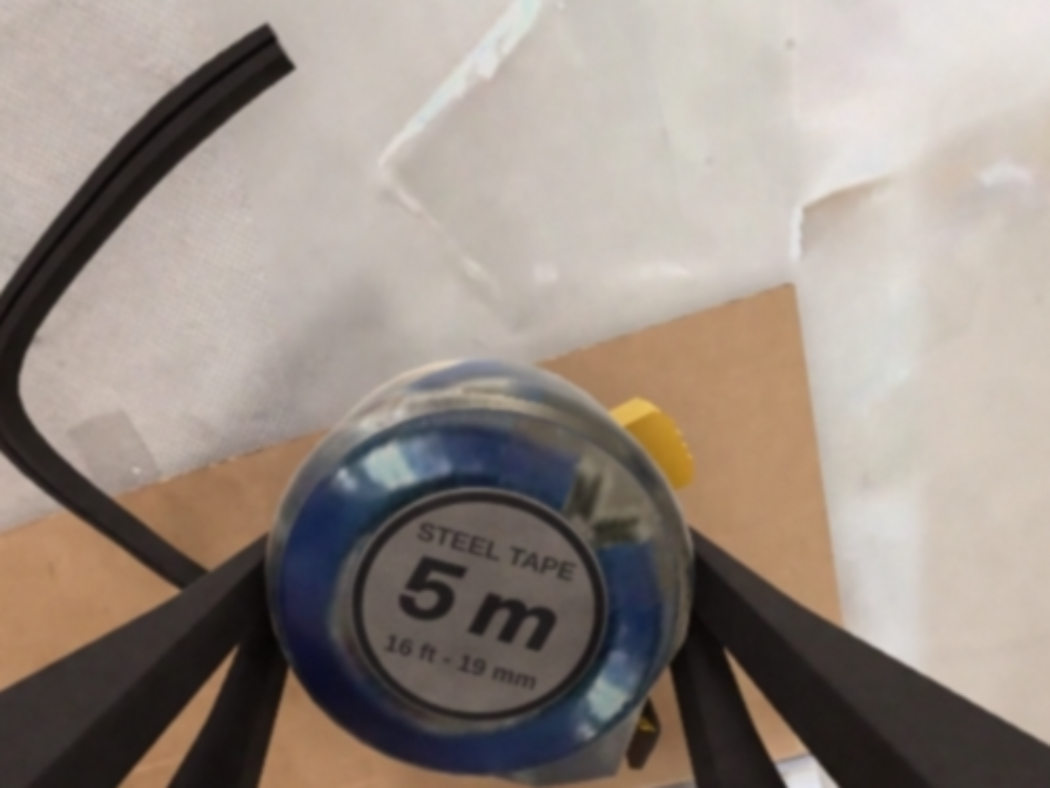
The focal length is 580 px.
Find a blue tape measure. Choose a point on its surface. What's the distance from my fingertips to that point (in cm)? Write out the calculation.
Where the fingertips would meet: pixel (478, 546), depth ≈ 11.4 cm
Blue tape measure: pixel (442, 538), depth ≈ 8.6 cm
Forward = object depth - fingertip depth = 8.6 - 11.4 = -2.8 cm
Right of the fingertips ≈ -0.6 cm
Down from the fingertips ≈ -0.7 cm
Straight-line distance = √(forward² + right² + down²) = √((-2.8)² + (-0.6)² + (-0.7)²) = 2.9 cm
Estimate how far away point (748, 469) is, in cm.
15.2
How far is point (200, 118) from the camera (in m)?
0.105
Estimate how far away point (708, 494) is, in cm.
15.4
